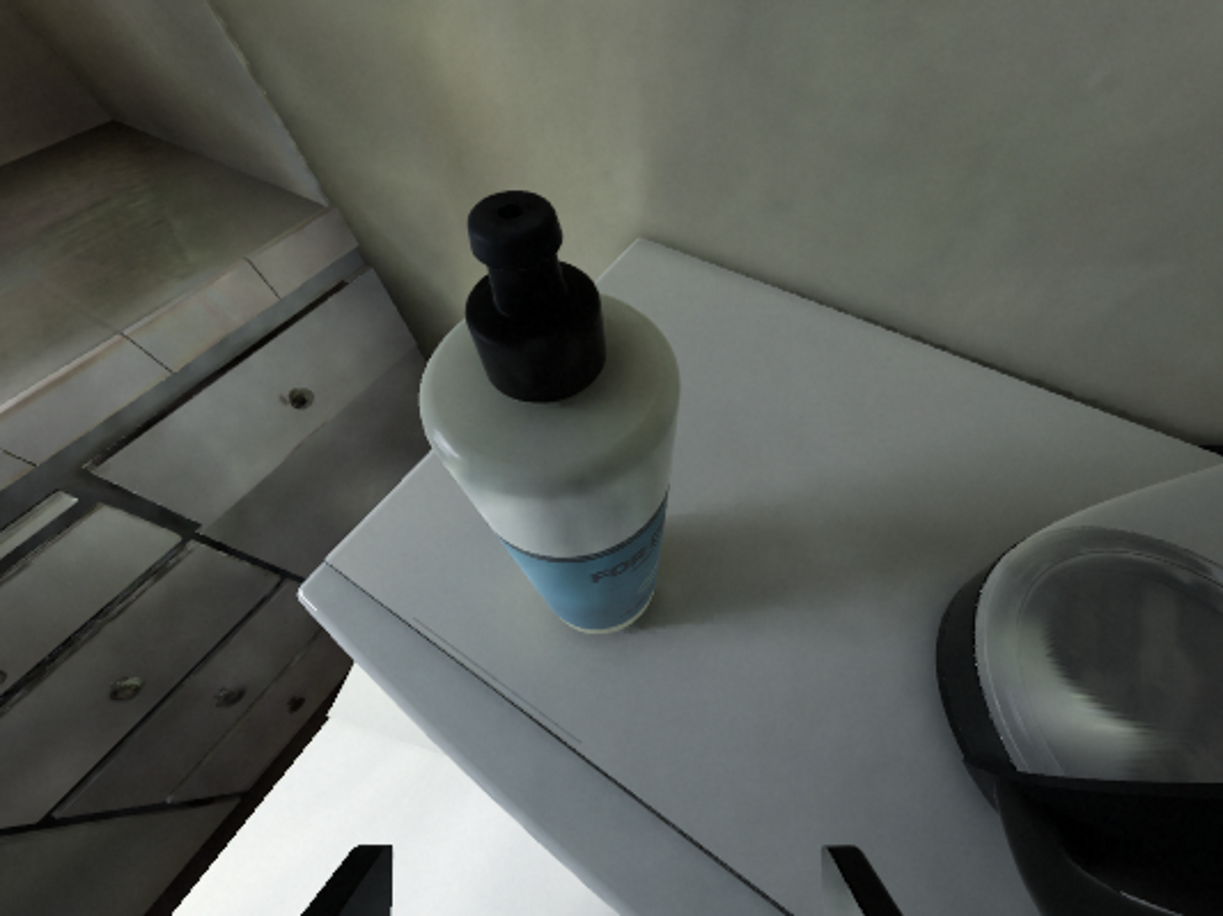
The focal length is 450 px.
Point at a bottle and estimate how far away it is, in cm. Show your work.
Position in the image: (606, 526)
Edge pixels: (484, 517), (679, 374)
Span in the image = √((679 − 484)² + (517 − 374)²) = 242 px
Physical span ≈ 5.7 cm
Depth = focal length × physical span / span in the image = 450 × 5.7 / 242 = 10.6 cm
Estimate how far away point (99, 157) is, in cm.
70.4
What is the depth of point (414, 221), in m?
0.571
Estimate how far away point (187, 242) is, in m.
0.594
